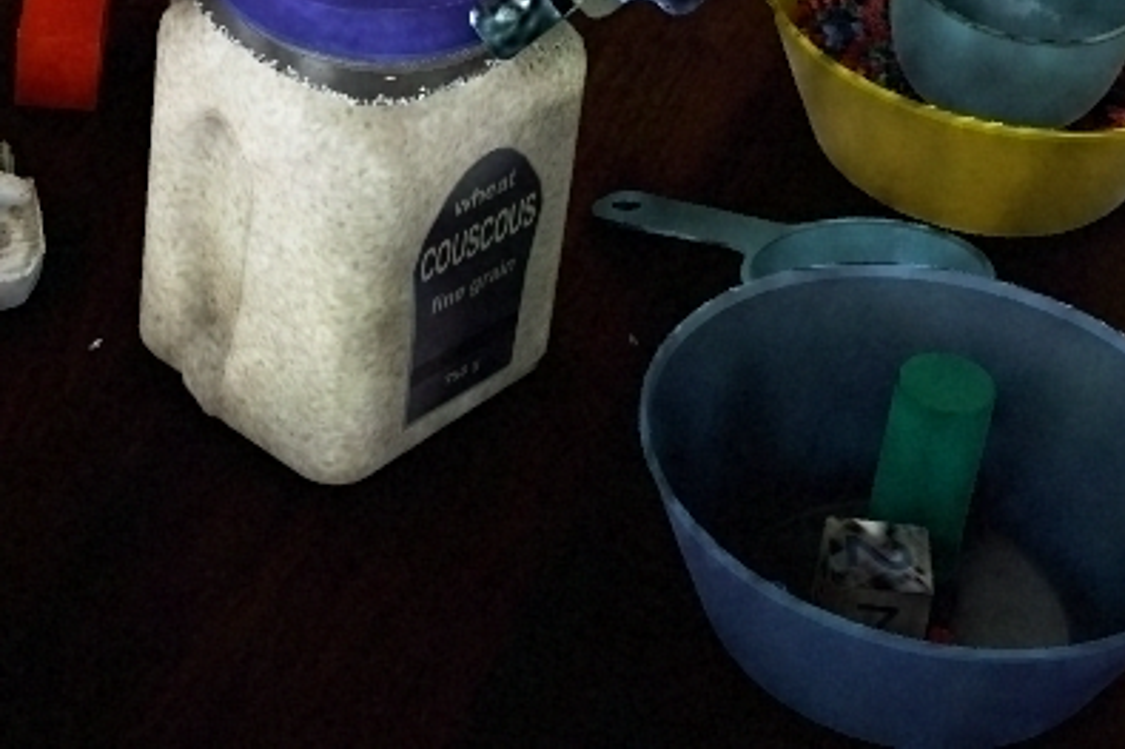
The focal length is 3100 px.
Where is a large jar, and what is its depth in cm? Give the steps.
Location: (428, 212)
Endpoints: (145, 216), (558, 265)
Size in pixels = sqrt((558 - 145)^2 + (265 - 216)^2) = 416 px
True size: about 12.7 cm
Distance from the camera = focal length * true size / size in pixels = 3100 * 12.7 / 416 = 94.6 cm
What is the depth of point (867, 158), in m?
1.075
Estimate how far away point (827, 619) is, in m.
0.810
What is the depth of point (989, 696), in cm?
82.8
